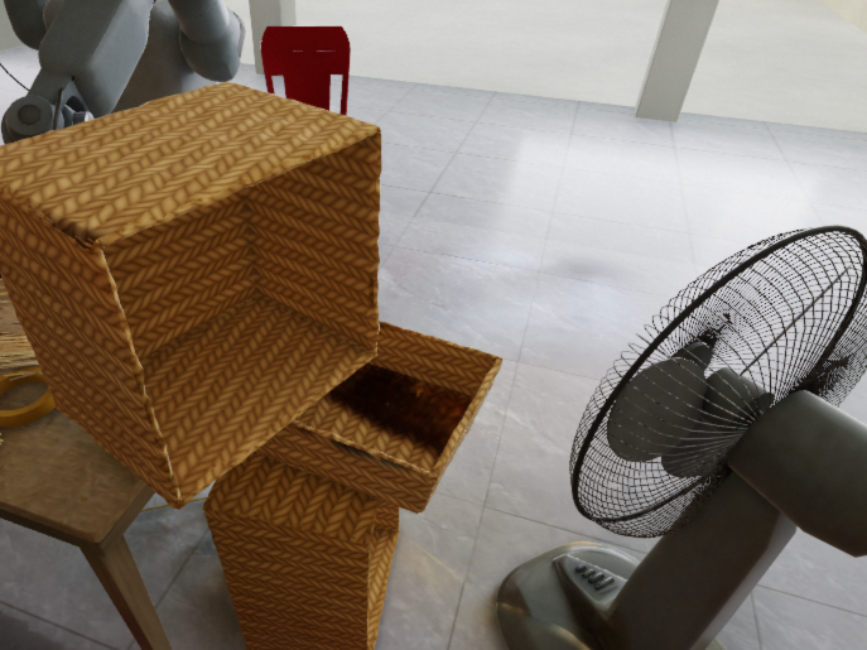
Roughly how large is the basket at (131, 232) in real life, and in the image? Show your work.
True size ≈ 41.0 cm
Edges: (32, 348), (379, 198)
Size in pixels = √((379 − 32)² + (348 − 198)²) = 378 px
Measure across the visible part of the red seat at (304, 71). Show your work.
True size ≈ 30.7 cm
Edges: (263, 71), (349, 71)
Size in pixels = 349 − 263 = 86 px
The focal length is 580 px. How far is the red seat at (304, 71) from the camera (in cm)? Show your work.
Depth = focal length × true size / size in pixels = 580 × 30.7 / 86 = 207.0 cm
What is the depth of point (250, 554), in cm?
77.2
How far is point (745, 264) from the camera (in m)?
0.515
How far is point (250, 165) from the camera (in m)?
0.516
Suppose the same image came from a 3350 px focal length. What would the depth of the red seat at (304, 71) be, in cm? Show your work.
Depth = focal length × true size / size in pixels = 3350 × 30.7 / 86 = 1195.9 cm
